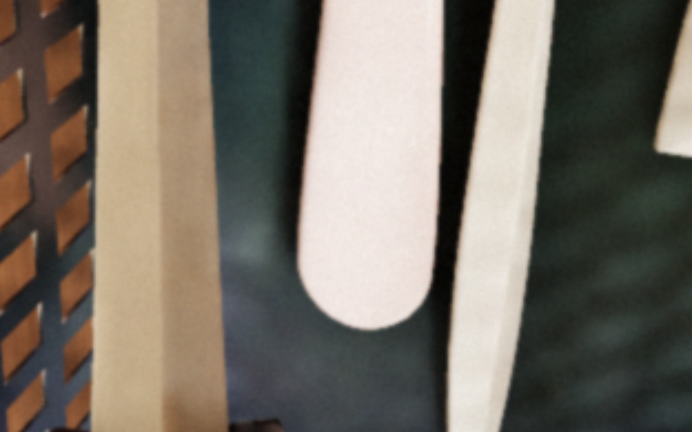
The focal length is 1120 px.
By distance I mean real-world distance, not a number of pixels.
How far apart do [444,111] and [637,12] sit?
0.03 m

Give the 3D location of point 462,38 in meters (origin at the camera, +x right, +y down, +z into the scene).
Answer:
(0.017, -0.026, 0.167)

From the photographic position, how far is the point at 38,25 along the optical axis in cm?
13.4

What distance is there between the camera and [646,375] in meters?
0.19

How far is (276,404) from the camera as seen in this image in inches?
8.47

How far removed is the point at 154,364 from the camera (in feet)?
0.26

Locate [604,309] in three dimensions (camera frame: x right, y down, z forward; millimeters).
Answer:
(40, 14, 185)

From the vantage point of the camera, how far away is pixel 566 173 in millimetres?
175

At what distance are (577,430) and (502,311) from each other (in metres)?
0.03

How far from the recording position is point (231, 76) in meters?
0.18

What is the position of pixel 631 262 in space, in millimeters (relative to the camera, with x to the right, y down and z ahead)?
(42, 7, 180)

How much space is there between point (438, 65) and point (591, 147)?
2.7 centimetres

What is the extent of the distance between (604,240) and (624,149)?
16 mm

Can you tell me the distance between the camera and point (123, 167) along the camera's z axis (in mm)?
78

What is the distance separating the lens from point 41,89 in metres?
0.14

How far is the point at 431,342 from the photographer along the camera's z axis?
0.649ft
